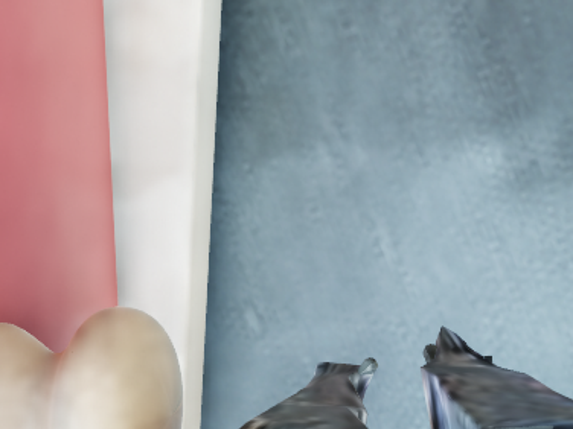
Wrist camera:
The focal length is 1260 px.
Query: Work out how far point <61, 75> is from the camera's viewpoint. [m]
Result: about 0.17 m
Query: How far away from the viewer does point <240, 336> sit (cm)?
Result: about 20 cm
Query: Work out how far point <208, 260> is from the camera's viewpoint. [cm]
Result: about 20 cm
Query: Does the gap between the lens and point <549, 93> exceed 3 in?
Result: yes
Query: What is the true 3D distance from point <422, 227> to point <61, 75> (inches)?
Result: about 2 in
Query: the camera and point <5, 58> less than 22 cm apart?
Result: yes
